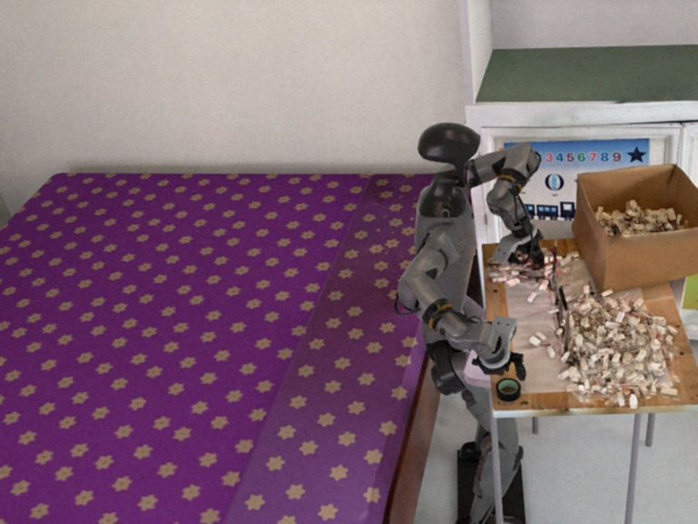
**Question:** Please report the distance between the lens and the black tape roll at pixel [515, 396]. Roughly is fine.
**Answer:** It's about 1.8 m away.

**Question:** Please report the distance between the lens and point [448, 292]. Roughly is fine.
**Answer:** It's about 2.0 m away.

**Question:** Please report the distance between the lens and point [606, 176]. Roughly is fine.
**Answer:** It's about 2.1 m away.

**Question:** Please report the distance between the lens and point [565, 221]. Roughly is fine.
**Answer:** It's about 2.3 m away.

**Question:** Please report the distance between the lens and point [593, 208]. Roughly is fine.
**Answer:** It's about 2.2 m away.

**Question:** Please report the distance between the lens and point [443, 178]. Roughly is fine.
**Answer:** It's about 1.9 m away.

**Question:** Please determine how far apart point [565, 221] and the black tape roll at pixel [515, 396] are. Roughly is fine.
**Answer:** Best guess: 0.7 m.

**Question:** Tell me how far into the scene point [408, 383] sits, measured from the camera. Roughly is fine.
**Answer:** It's about 2.4 m away.

